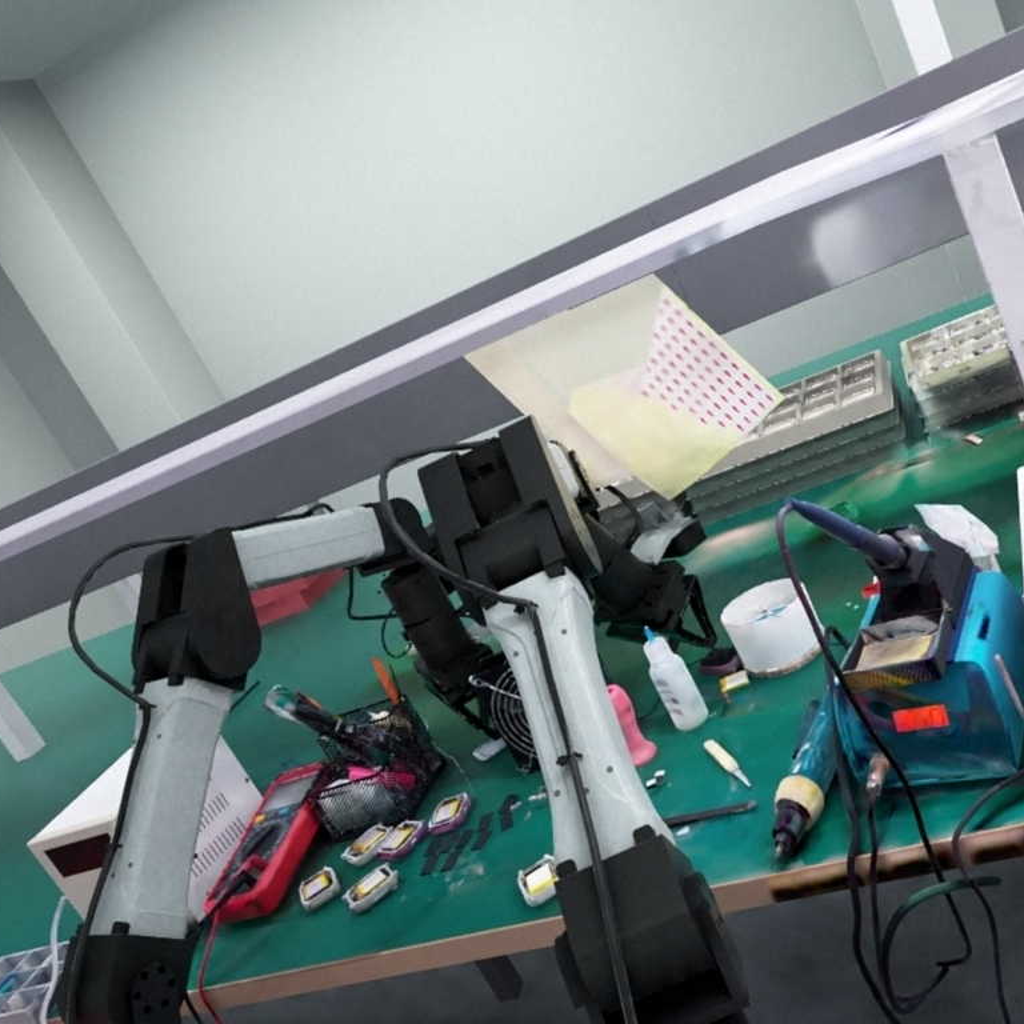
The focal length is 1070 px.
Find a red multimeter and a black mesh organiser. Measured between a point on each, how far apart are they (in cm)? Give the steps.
Red multimeter: at (260, 855), depth ≈ 109.7 cm
Black mesh organiser: at (356, 818), depth ≈ 112.5 cm
Gap across the image ≈ 9.6 cm
Depth gap = 112.5 − 109.7 = 2.8 cm
Straight-line distance = √(gap across the image² + depth gap²) = √(9.6² + 2.8²) = 10.0 cm
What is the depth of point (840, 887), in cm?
77.4
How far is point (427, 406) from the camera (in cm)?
152.5
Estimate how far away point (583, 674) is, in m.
0.655
